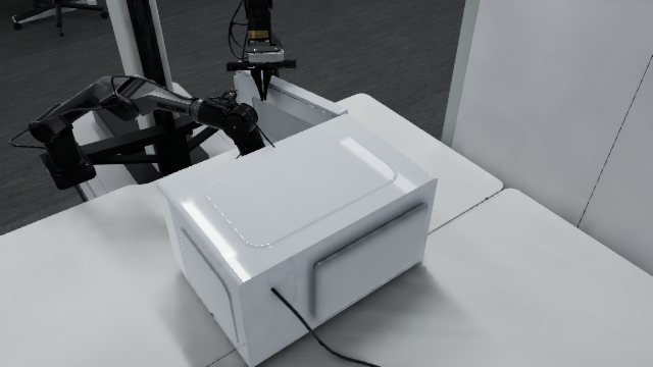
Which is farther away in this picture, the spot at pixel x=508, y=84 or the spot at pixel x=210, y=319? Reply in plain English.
The spot at pixel x=508, y=84 is further away.
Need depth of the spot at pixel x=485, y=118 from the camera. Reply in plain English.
Roughly 139.6 cm.
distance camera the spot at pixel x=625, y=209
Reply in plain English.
Close to 117.1 cm.
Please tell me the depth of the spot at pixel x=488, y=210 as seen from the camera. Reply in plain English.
It's about 133.9 cm away.
